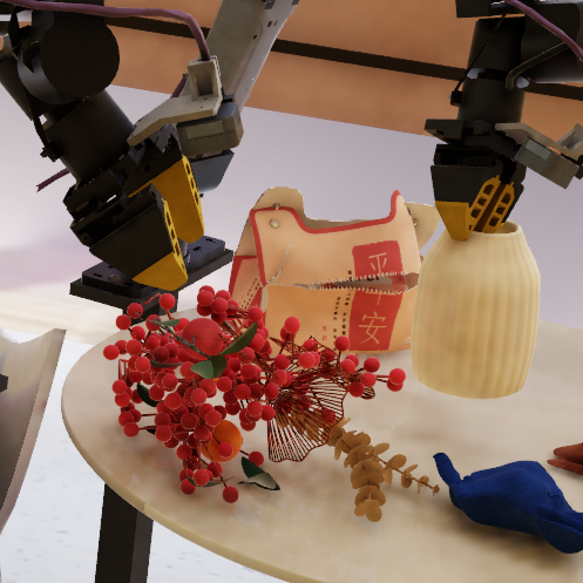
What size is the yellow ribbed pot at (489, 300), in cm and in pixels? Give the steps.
Physical size: about 14.9 cm
Edge pixels: (468, 398), (483, 232)
Size in the image = sqrt((483 - 468)^2 + (398 - 232)^2) = 167 px
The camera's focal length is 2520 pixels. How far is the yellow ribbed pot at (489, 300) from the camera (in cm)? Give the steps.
Depth = focal length * physical size / size in the image = 2520 * 14.9 / 167 = 224.8 cm
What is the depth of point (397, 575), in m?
2.007
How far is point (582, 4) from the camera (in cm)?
218.4
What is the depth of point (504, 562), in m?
2.051
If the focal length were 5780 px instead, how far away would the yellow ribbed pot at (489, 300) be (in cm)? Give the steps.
Depth = focal length * physical size / size in the image = 5780 * 14.9 / 167 = 515.7 cm
